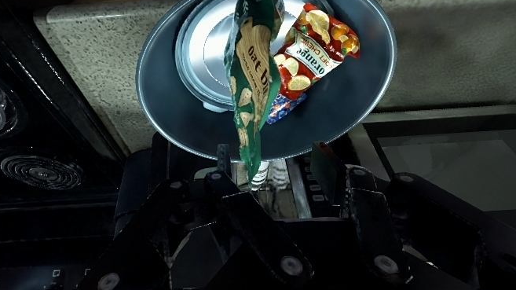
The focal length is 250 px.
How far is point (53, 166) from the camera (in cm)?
52.1
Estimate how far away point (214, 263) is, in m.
0.43
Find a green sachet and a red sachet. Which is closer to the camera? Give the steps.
Green sachet: at (249, 77), depth ≈ 22.9 cm
Red sachet: at (311, 36), depth ≈ 32.4 cm
Compare the depths: 22.9 < 32.4
Closer: green sachet
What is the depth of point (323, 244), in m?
0.08
